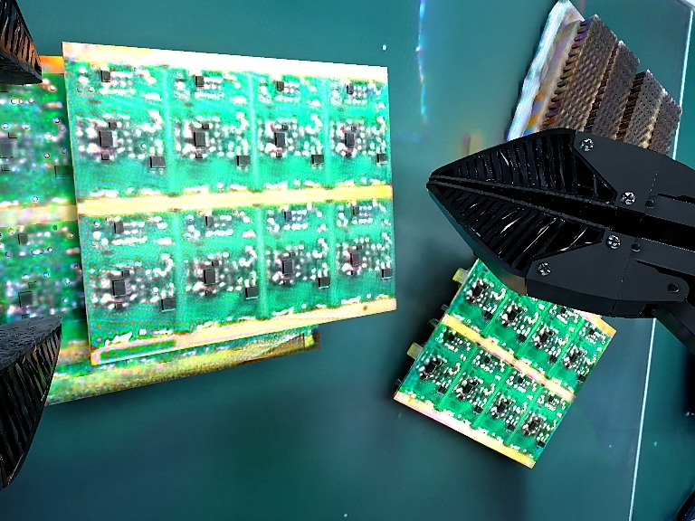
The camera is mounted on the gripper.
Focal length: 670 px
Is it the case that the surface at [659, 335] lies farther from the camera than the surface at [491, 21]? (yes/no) yes
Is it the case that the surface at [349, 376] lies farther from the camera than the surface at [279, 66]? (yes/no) yes
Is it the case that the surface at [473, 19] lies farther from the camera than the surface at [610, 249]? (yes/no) yes
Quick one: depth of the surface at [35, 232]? 8.2 inches
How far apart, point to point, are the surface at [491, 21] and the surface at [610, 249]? 7.9 inches
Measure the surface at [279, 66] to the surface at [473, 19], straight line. 6.8 inches
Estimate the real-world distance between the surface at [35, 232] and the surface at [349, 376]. 6.8 inches
